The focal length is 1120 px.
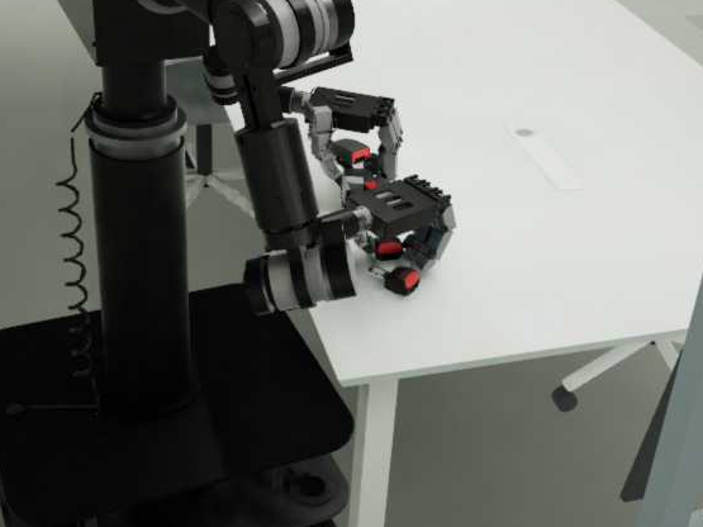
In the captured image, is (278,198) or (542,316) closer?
(278,198)

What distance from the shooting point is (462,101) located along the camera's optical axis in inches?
100.44

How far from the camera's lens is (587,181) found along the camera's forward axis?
2.26 metres

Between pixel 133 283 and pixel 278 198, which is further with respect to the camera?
pixel 133 283

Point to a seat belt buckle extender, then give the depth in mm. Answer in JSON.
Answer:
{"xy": [404, 275], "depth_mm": 1883}

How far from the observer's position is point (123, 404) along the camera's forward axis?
2.11 m

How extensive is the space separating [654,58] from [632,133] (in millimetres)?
473

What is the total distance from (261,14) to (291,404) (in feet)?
3.29

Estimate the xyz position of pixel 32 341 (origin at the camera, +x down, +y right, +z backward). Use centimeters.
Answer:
(15.6, -63.9, -227.5)

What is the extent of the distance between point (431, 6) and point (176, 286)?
4.617 feet

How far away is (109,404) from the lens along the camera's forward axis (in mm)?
2110

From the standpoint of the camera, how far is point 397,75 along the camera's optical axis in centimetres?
265.5

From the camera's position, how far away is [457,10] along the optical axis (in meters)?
3.05

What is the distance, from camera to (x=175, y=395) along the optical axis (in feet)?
6.95

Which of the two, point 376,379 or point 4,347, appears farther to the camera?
point 4,347

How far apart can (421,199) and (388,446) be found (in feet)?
1.36

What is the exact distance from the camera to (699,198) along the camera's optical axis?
2.23 meters

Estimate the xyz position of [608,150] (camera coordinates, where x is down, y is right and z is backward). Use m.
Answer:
(-0.245, 0.556, -2.389)
